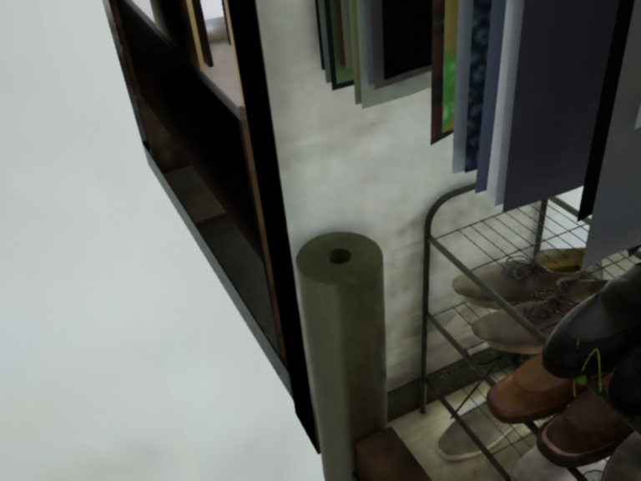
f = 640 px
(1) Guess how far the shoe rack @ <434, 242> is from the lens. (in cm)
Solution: 119.0 centimeters
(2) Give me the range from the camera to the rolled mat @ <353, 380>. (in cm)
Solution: 113.1 centimeters
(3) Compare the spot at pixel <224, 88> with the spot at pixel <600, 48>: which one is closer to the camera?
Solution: the spot at pixel <600, 48>
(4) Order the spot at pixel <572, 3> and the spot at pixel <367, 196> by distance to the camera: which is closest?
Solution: the spot at pixel <572, 3>
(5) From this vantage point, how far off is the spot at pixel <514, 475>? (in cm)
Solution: 120.1 centimeters
